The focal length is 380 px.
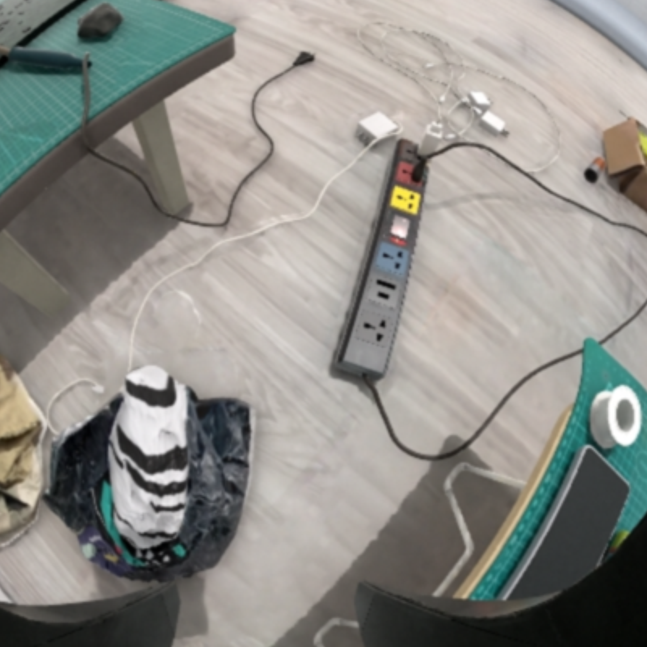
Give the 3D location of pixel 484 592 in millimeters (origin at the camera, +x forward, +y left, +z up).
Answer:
(201, -115, -178)

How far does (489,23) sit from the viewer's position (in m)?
0.873

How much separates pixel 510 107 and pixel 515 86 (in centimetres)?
11.5

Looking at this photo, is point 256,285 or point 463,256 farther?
point 463,256

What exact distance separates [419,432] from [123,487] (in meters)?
0.356

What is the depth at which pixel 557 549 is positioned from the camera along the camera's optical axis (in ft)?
0.663

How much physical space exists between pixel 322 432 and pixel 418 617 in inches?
15.87

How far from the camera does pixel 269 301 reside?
50.3cm

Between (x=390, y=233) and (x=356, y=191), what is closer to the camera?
(x=390, y=233)

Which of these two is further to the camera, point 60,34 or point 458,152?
point 458,152

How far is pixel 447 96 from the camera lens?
0.692 meters

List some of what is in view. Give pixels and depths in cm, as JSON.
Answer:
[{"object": "cardboard box", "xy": [628, 167], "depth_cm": 63.6}, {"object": "dark grey power strip", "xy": [390, 238], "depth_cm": 51.0}]

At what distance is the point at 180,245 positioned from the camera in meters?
0.513

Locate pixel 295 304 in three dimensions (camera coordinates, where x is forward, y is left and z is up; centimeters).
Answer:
(50.6, 3.7, 2.5)

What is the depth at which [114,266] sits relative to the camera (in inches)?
19.33

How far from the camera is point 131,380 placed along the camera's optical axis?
37.5 centimetres

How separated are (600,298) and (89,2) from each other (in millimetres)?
939

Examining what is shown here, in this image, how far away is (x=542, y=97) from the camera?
759 mm
